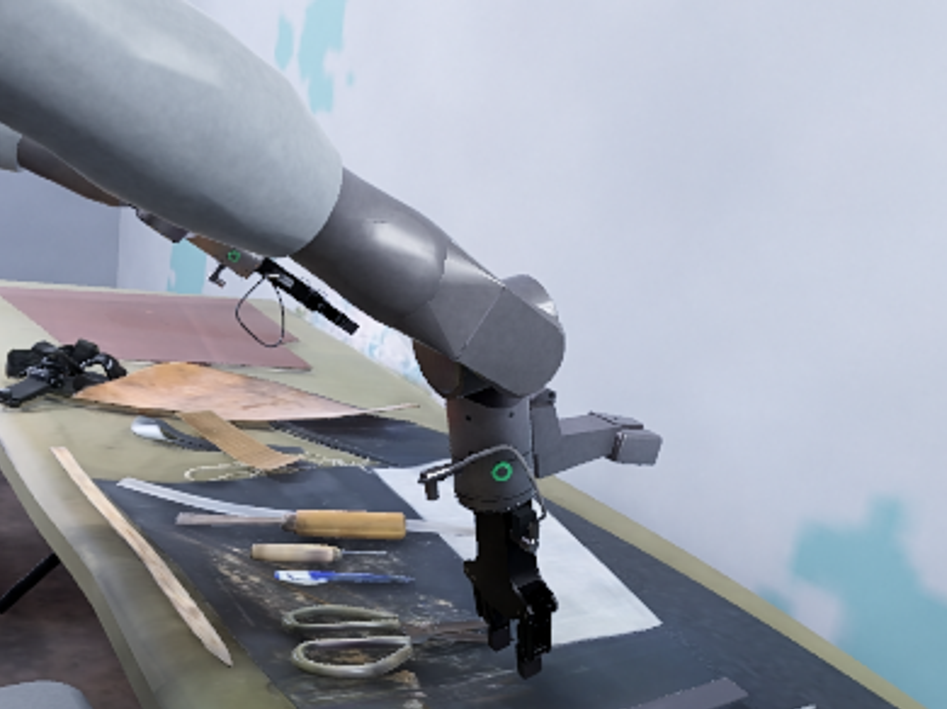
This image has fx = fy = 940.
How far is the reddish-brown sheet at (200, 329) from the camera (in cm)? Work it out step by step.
Physical size ≈ 48.7 cm
Edge pixels: (34, 321), (293, 335)
Size in pixels = √((293 - 34)² + (335 - 321)²) = 259 px
Depth = focal length × physical size / size in pixels = 940 × 48.7 / 259 = 176.7 cm
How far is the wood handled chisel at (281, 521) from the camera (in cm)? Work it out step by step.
Physical size ≈ 24.7 cm
Edge pixels: (177, 517), (404, 526)
Size in pixels = √((404 - 177)² + (526 - 517)²) = 227 px
Depth = focal length × physical size / size in pixels = 940 × 24.7 / 227 = 102.3 cm
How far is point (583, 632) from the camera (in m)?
0.945
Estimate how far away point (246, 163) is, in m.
0.431
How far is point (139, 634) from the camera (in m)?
0.795
